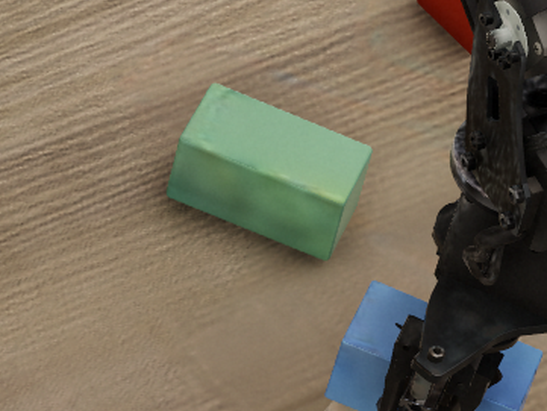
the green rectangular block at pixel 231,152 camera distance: 1.86 m
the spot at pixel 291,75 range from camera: 1.93 m
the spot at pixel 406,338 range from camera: 1.74 m
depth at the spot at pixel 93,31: 1.93 m
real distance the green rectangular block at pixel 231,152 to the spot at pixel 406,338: 0.15 m
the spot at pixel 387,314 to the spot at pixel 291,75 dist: 0.17 m
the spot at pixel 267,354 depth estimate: 1.85 m
